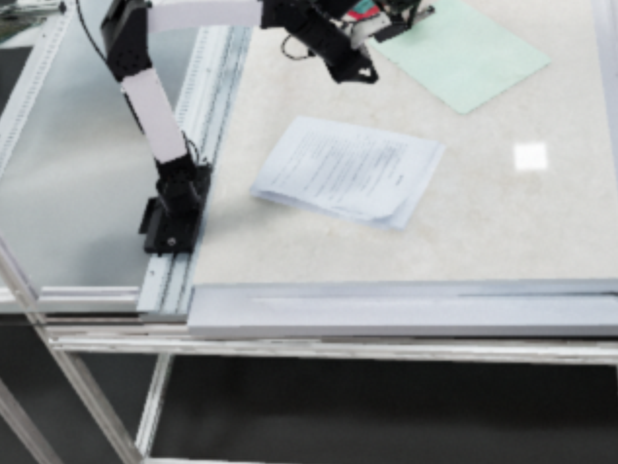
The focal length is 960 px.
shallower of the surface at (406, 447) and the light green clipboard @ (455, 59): light green clipboard @ (455, 59)
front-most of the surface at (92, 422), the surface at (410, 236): surface at (410, 236)
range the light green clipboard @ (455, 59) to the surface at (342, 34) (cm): 41
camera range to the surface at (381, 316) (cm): 155
